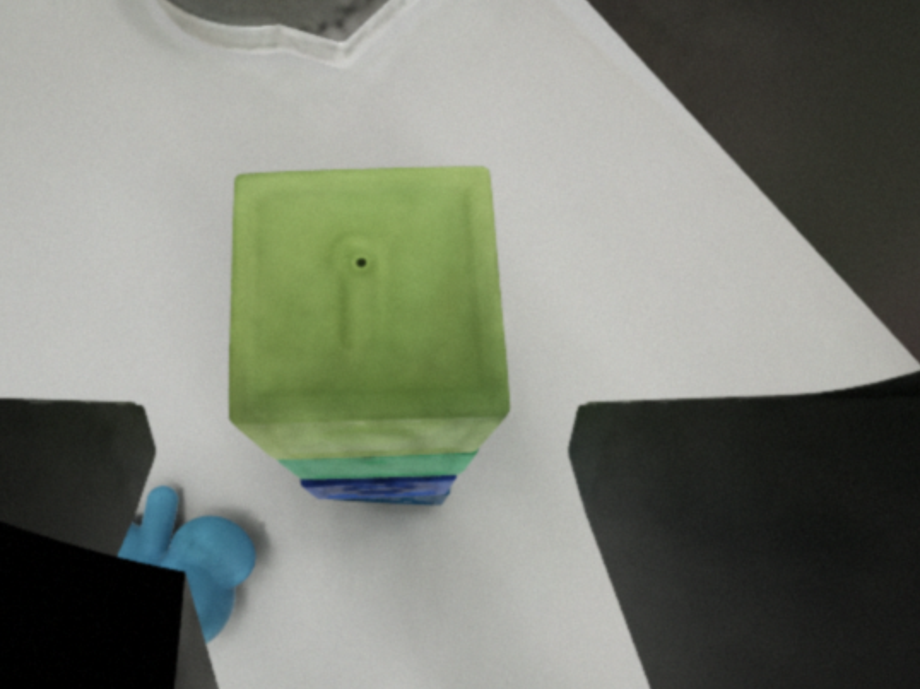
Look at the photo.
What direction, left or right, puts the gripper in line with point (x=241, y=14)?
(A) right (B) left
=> (B) left
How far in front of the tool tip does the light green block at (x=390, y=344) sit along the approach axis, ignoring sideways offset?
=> 0.8 inches.
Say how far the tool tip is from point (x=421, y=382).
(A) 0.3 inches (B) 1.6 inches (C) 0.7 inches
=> (C) 0.7 inches
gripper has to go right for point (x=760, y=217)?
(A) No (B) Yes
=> (B) Yes
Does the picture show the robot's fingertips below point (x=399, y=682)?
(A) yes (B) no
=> (B) no
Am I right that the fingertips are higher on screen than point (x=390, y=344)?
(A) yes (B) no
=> (B) no
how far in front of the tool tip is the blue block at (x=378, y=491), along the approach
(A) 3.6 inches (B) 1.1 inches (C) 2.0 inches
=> (A) 3.6 inches
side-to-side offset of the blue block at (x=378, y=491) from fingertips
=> Right 0.1 inches.
